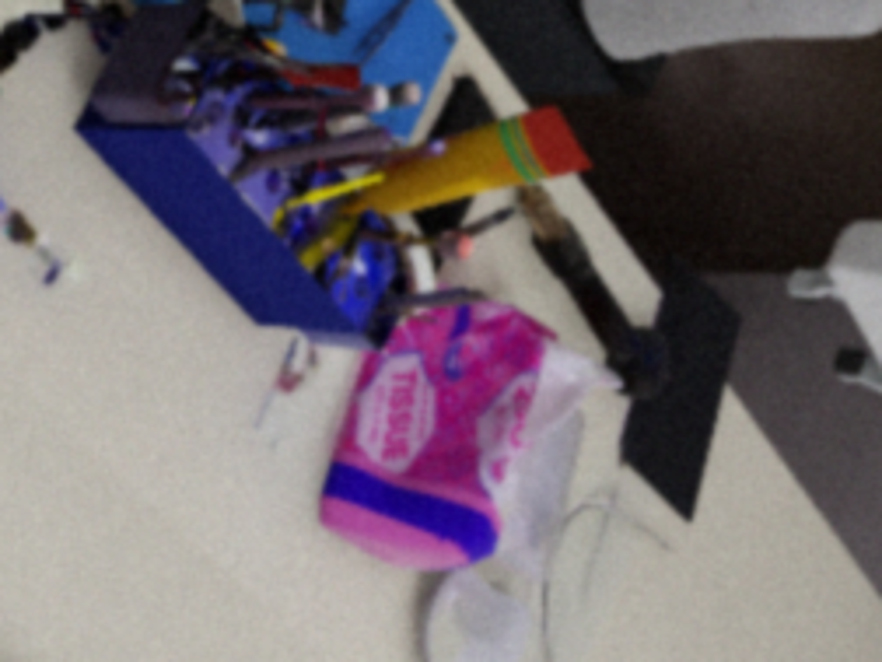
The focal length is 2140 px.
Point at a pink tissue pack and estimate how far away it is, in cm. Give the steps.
Pixel: (446, 376)
Opposite edges: (359, 545), (534, 319)
Apparent size = sqrt((534 - 359)^2 + (545 - 319)^2) = 286 px
Actual size: about 20.5 cm
Depth = focal length * actual size / apparent size = 2140 * 20.5 / 286 = 153.4 cm
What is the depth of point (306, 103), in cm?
126.7
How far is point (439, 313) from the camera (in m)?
1.540
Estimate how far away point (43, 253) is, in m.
1.299
